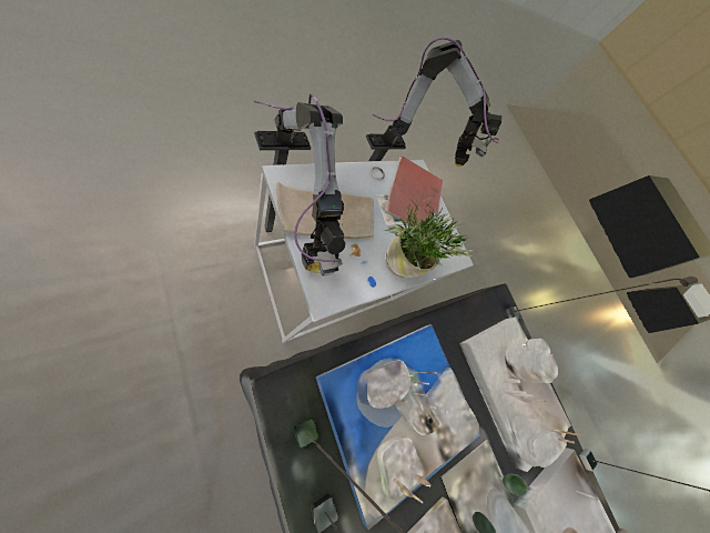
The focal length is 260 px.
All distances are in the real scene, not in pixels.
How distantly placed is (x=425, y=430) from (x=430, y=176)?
3.676ft

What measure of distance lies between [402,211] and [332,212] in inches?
19.91

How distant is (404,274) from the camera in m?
0.961

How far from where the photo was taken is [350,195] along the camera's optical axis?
3.516 ft

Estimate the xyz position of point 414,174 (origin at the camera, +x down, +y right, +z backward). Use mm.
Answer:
(-455, 295, -1273)

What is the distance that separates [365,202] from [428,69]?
0.524 m

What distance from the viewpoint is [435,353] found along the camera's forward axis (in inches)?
38.38

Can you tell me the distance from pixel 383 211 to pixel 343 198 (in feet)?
0.626

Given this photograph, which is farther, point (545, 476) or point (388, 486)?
point (545, 476)

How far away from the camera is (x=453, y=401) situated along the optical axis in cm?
92.9

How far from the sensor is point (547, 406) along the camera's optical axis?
42.11 inches

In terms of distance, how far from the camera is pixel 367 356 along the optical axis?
34.27 inches

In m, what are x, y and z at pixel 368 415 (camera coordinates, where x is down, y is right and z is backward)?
(0.468, 0.043, -0.803)

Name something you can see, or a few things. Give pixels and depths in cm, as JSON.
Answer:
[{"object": "white model", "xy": [515, 361], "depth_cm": 102.3}, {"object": "lamp", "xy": [321, 508], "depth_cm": 68.9}, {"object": "blue rectangular board", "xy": [399, 425], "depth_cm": 82.8}, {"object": "green plant", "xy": [402, 254], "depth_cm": 89.3}]

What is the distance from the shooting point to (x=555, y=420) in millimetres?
1032

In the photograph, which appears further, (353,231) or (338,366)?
(353,231)

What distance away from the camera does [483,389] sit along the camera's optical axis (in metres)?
1.020

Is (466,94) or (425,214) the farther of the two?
(425,214)
